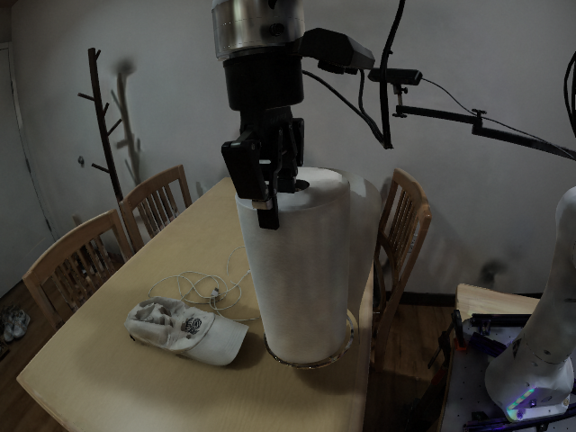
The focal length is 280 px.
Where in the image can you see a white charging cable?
(213, 294)

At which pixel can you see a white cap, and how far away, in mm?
(187,328), 539 mm

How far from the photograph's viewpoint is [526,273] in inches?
52.01

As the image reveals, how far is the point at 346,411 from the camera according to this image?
40.2cm

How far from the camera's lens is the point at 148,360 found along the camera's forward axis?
0.499 metres

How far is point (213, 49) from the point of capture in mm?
1171

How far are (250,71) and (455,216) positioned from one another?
4.605 feet

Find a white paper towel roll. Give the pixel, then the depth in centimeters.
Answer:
(305,281), 33.4 centimeters

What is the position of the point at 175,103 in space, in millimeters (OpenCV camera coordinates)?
(-597, -597, 1340)

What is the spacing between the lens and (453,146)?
113.9 centimetres

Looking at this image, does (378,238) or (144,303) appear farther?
(378,238)

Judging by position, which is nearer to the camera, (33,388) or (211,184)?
(33,388)

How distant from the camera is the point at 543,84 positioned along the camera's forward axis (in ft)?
2.818

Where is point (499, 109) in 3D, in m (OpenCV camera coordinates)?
(0.980, -0.493, 0.993)

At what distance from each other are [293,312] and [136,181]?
1651mm

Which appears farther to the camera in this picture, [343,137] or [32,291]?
[343,137]

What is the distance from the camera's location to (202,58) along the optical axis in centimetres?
119.9

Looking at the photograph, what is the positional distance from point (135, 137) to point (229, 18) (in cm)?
158.6

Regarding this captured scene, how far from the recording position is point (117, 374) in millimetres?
456

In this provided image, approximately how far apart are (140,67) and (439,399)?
1.973 meters

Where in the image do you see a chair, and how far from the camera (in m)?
[134, 197], 1.099 m
